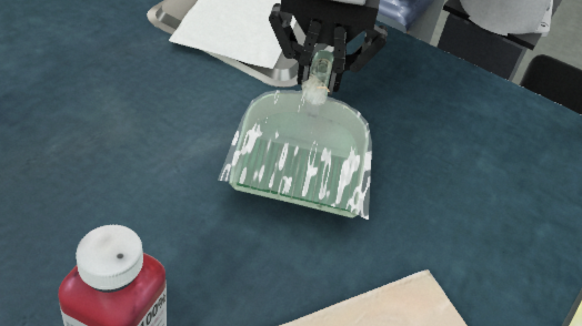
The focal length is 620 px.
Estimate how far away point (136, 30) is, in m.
0.874
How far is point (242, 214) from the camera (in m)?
0.680
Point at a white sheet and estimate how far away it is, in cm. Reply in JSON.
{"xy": [224, 8], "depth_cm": 92.3}
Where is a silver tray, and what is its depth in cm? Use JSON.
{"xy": [173, 6], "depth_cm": 90.6}
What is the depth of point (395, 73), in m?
0.919
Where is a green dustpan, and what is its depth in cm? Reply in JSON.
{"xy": [322, 154], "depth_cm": 66.8}
